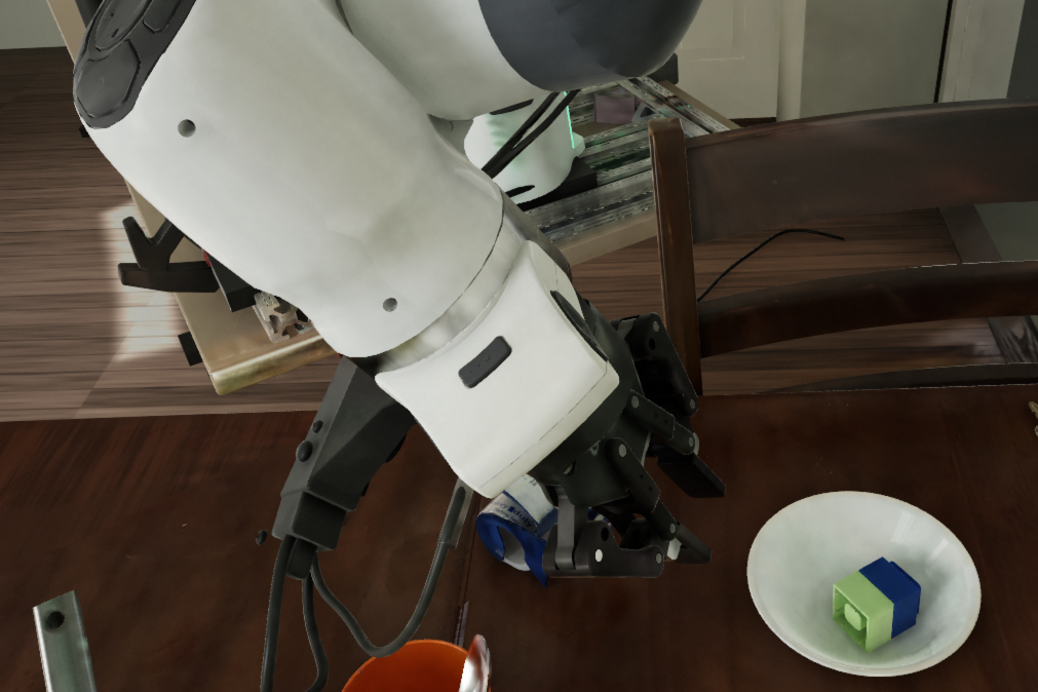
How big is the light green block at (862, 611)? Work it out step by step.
Physical span ≈ 4.8 cm
Opposite edges: (834, 583), (891, 639)
Span in pixels = √((891 − 834)² + (639 − 583)²) = 80 px
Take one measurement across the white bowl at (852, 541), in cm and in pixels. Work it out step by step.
Physical span ≈ 13.6 cm
Opposite edges: (749, 555), (979, 612)
Span in pixels = √((979 − 749)² + (612 − 555)²) = 237 px
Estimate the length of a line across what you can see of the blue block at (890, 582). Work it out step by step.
Physical span ≈ 4.4 cm
Opposite edges: (879, 558), (912, 626)
Span in pixels = √((912 − 879)² + (626 − 558)²) = 76 px
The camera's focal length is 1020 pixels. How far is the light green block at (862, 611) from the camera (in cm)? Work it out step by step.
Depth = focal length × physical span ÷ span in pixels = 1020 × 4.8 ÷ 80 = 61.2 cm
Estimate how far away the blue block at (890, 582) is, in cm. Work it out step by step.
Depth = focal length × physical span ÷ span in pixels = 1020 × 4.4 ÷ 76 = 59.1 cm
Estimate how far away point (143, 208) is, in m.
1.056
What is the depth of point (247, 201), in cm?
31.2
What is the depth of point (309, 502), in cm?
42.4
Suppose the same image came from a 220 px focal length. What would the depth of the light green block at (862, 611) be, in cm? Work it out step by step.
Depth = focal length × physical span ÷ span in pixels = 220 × 4.8 ÷ 80 = 13.2 cm
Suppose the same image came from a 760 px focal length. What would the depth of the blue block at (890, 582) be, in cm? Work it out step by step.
Depth = focal length × physical span ÷ span in pixels = 760 × 4.4 ÷ 76 = 44.0 cm
